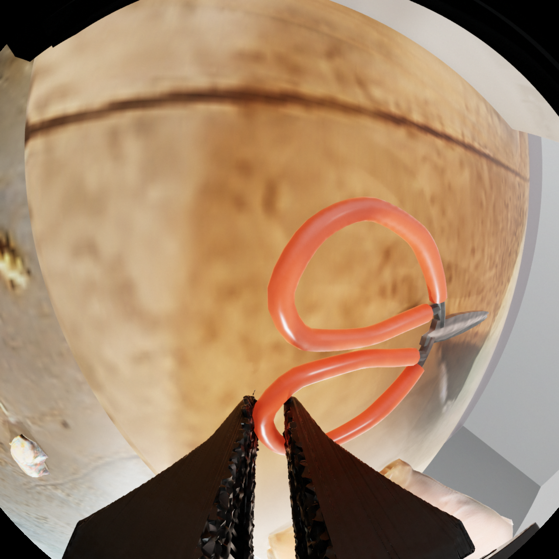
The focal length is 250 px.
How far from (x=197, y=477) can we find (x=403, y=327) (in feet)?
0.30

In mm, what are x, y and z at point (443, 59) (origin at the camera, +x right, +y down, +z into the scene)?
(99, -133, 83)

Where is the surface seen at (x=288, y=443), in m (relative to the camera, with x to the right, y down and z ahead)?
(0.003, 0.048, 0.062)

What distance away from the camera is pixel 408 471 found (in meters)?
0.23

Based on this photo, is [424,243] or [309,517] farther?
[424,243]

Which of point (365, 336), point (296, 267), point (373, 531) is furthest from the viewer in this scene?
point (365, 336)

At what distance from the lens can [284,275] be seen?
64mm

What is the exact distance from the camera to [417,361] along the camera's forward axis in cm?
10.7

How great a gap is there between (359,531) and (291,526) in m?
0.34

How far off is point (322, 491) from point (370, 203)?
74mm

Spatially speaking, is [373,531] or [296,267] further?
[296,267]

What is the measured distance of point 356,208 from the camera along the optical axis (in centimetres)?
6.8

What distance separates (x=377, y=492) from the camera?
0.095 feet

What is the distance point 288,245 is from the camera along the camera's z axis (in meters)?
0.07

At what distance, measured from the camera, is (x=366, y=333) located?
0.09 meters

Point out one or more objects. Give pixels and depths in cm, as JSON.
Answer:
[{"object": "red handled shears", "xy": [286, 268], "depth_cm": 6.4}]

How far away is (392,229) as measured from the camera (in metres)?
0.08

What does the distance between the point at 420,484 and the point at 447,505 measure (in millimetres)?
56
